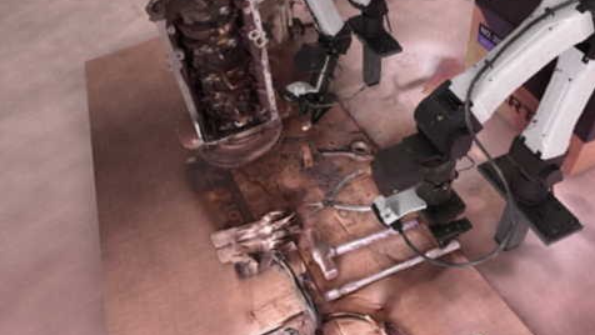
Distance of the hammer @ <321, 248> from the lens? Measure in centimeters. Approximately 99.1 cm
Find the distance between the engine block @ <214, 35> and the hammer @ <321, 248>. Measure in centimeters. Approximately 52.5 cm
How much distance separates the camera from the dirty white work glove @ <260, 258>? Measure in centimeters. Approximately 101.5 cm
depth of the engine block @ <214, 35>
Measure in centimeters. Approximately 100.4 cm
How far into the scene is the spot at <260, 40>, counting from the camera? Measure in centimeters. Approximately 106.4 cm
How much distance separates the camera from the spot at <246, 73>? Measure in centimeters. Approximately 113.2 cm
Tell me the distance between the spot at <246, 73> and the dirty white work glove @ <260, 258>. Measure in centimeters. Approximately 45.6 cm
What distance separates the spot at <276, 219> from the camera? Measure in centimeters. Approximately 108.3 cm
